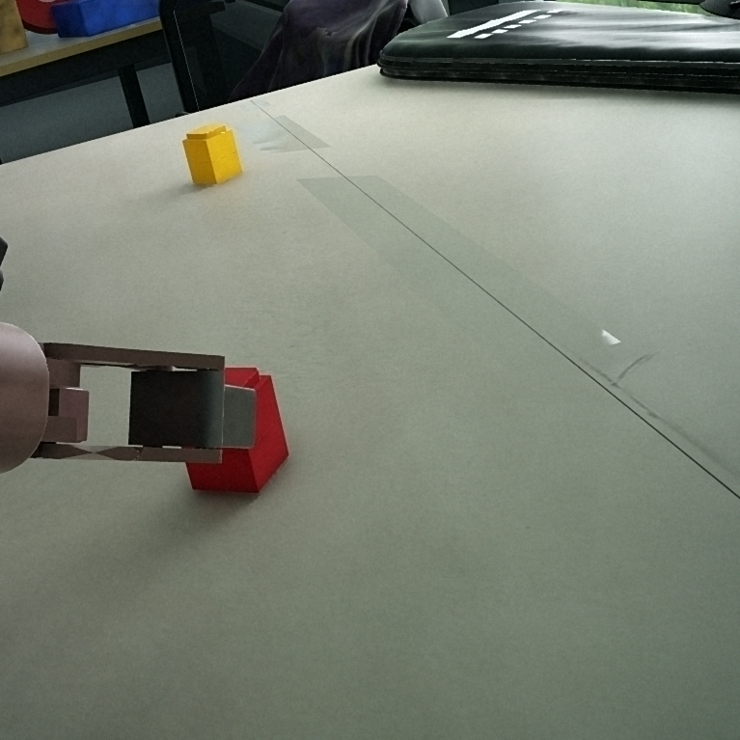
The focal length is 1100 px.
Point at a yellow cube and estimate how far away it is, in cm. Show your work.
Location: (219, 149)
Endpoints: (187, 160), (237, 148)
Apparent size = √((237 − 187)² + (160 − 148)²) = 51 px
Physical size ≈ 4.5 cm
Distance from the camera = focal length × physical size ÷ apparent size = 1100 × 4.5 ÷ 51 = 97.1 cm
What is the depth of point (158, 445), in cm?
32.1
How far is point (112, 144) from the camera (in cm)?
120.1
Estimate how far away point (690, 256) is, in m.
0.57
